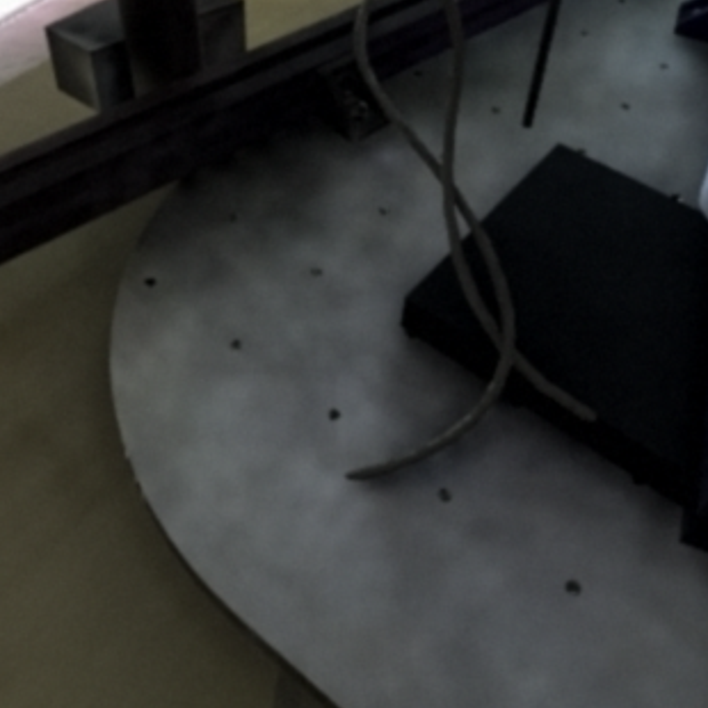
**How far into the scene is the point at (437, 119), counting from the camera? Answer in m. Tell me briefly.**
Roughly 0.353 meters from the viewpoint.

**How far into the scene is the point at (142, 521), counting from the camera? Answer in m. Tell me briefly.**
Roughly 0.255 meters from the viewpoint.

**How far into the scene is the point at (649, 234), counting from the camera? Answer in m. Tell me briefly.**
Roughly 0.301 meters from the viewpoint.

**How far into the scene is the point at (208, 485), counting from the camera? Answer in m. Tell me briefly.**
Roughly 0.252 meters from the viewpoint.

**How far into the scene is the point at (686, 364), counting from the camera? Answer in m. Tell me briefly.**
Roughly 0.269 meters from the viewpoint.

